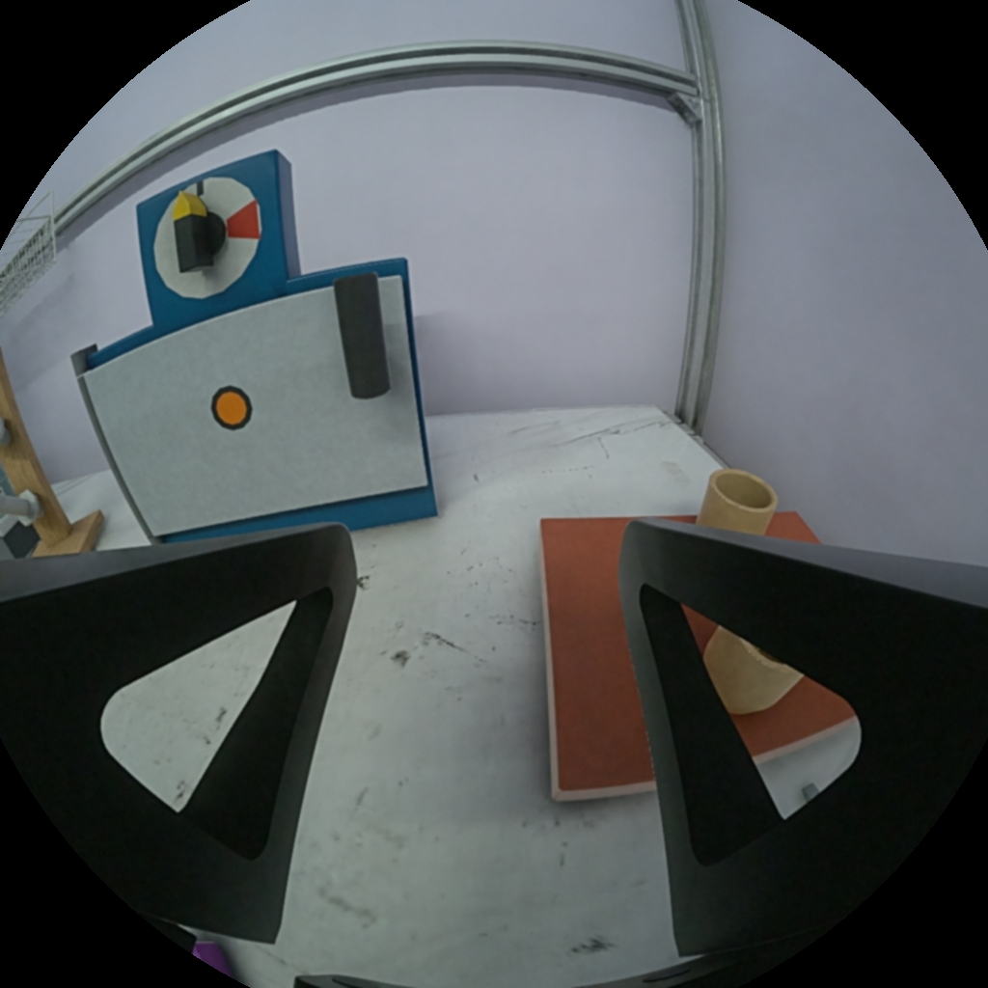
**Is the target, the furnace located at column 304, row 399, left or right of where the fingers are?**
Confirmed: left.

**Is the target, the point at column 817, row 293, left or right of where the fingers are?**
Confirmed: right.

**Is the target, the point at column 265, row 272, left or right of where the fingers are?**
Confirmed: left.

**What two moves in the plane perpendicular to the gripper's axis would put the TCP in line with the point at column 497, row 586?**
Shift 0.004 m right and 0.078 m down.

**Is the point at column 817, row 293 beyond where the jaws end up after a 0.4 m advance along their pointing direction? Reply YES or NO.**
NO

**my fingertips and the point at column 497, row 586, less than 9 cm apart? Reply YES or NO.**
NO

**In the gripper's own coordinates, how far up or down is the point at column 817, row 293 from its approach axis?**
The gripper should go 0.112 m up.

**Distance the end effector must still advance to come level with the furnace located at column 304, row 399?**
0.109 m forward.

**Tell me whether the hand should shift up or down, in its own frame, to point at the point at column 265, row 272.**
Go up.

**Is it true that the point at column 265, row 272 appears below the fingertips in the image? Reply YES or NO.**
NO.

